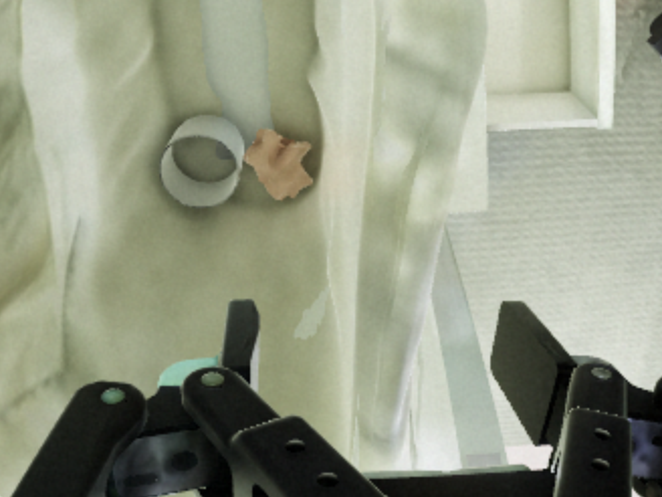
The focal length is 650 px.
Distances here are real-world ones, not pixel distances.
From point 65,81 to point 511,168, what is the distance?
39.92 inches

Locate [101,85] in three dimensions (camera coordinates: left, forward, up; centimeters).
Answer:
(11.9, 31.9, 8.7)

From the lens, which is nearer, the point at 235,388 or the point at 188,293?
the point at 235,388

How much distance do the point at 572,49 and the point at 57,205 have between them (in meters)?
0.424

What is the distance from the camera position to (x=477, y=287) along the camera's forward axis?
4.302 ft

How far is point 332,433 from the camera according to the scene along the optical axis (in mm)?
253

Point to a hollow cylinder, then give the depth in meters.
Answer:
(218,128), 0.420 meters

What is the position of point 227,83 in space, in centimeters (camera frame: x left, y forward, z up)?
(7.0, 42.8, 11.3)

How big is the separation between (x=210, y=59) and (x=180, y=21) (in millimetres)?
34

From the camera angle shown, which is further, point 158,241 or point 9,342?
point 158,241

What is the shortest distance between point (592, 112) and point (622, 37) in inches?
27.69

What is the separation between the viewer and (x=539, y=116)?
477 millimetres

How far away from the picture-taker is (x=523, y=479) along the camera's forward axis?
0.318ft

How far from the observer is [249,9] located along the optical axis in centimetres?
40.2

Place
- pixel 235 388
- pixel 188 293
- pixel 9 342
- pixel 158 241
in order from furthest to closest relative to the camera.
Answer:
pixel 158 241 > pixel 188 293 > pixel 9 342 > pixel 235 388

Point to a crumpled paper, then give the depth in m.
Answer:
(263, 154), 0.412 m

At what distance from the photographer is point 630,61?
3.476 ft

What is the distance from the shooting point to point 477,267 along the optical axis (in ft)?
4.223

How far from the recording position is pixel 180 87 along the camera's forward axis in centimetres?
42.4
